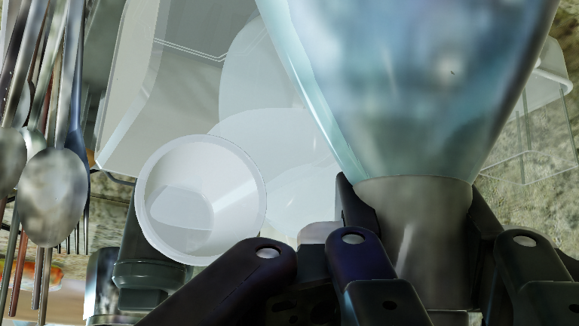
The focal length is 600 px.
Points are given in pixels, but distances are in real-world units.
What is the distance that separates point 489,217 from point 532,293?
0.041 metres

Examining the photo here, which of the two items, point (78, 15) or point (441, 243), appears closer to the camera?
point (441, 243)

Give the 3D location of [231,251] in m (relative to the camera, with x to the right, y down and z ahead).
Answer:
(-0.012, 0.018, 0.121)

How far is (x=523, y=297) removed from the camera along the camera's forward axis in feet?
0.350

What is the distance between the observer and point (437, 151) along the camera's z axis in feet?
0.480

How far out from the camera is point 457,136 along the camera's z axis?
148mm

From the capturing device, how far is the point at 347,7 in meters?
0.147

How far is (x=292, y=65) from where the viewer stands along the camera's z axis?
0.520ft

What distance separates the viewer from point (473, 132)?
0.490 feet

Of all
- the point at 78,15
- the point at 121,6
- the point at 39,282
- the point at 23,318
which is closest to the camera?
the point at 78,15

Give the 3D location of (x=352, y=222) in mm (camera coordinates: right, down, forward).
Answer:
(15, 14, 139)

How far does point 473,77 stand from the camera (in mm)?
148

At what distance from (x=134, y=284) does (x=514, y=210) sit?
0.444 metres

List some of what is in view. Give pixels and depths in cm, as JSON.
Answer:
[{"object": "spoon", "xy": [38, 184], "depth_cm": 36.8}, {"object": "white cup", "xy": [176, 214], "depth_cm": 42.7}]

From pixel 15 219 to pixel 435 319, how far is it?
0.384 metres

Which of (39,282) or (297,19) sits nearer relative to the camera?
(297,19)

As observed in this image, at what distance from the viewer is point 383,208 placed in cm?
14.4
